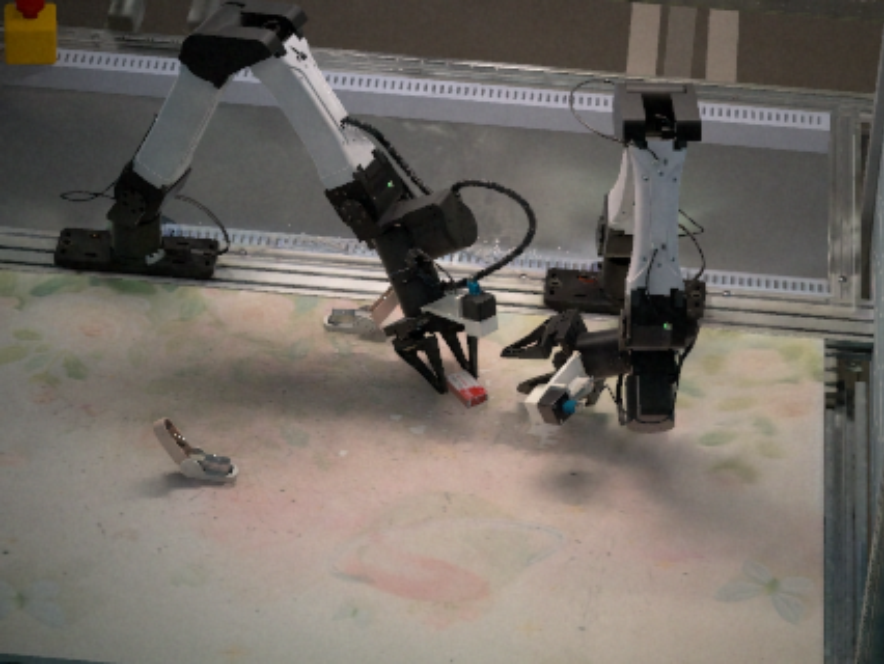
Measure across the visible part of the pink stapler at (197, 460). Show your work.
Physical size ≈ 10.6 cm
Endpoints: (153, 432), (230, 482)
Apparent size = √((230 − 153)² + (482 − 432)²) = 92 px
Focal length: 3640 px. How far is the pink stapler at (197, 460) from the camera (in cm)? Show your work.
Depth = focal length × physical size ÷ apparent size = 3640 × 10.6 ÷ 92 = 419.4 cm
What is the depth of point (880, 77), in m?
4.605
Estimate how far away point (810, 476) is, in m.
4.274
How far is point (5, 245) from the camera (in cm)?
455.8
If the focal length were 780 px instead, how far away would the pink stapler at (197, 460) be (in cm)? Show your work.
Depth = focal length × physical size ÷ apparent size = 780 × 10.6 ÷ 92 = 89.9 cm
